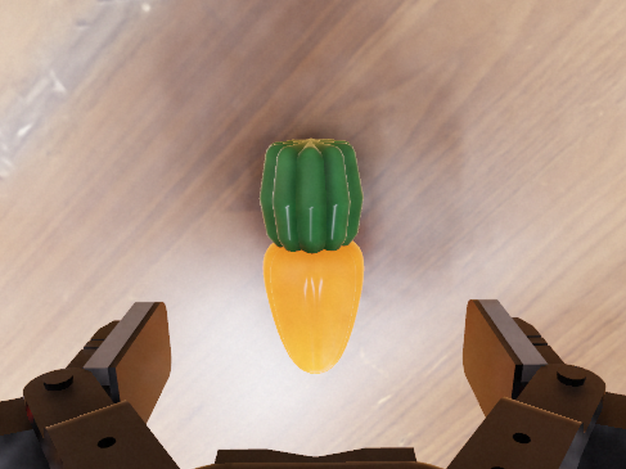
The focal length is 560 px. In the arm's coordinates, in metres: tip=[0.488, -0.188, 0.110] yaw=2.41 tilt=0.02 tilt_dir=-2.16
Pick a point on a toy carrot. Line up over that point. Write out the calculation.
Toy carrot: at (316, 197)
Going straight down, the gripper lands at: (318, 271)
Gap right in the picture ≈ -0.001 m
Gap up in the picture ≈ 0.026 m
Picture right, in the arm's axes = (cos(yaw), sin(yaw)) = (cos(2.41), sin(2.41)) = (-0.744, 0.668)
Picture up, in the arm's axes = (-sin(yaw), cos(yaw)) = (-0.668, -0.744)
Move = gap right · picture right + gap up · picture up = -0.001 · (-0.744, 0.668) + 0.026 · (-0.668, -0.744) = (-0.017, -0.020) m
New position = tip + move = (0.488, -0.188) + (-0.017, -0.020) = (0.471, -0.208) m
Distance to move = √((-0.017)² + (-0.020)²) = 0.026 m
Lined up before the move (within 0.02 m)? 0.026 ≥ 0.02, so no
